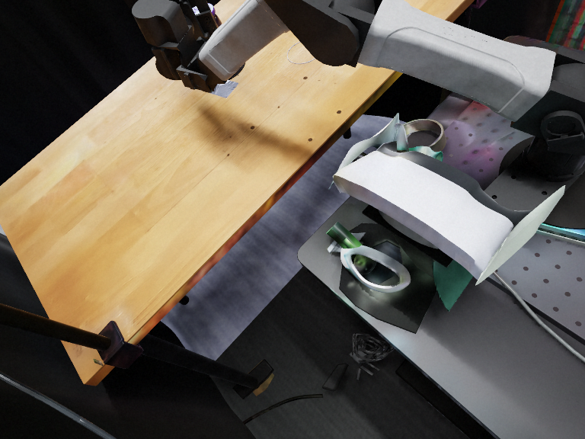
Estimate depth: the white vr headset at 462,231. Tell me briefly.
About 32.7cm from the camera.
Is point 477,308 or is the wide open ring at 436,147 the farther one from the camera? Answer in a sentence.
That's the wide open ring at 436,147.
In this picture, how far from the camera is point 14,247? Answer in a sentence.
Its depth is about 73.7cm.
At what distance from the camera does point 198,325 appear? Answer in a sentence.
The depth is 148.6cm.
How far does point 429,68 lie from the point of view of this shot? Answer in a sentence.
The camera is 42.6cm from point 429,68.
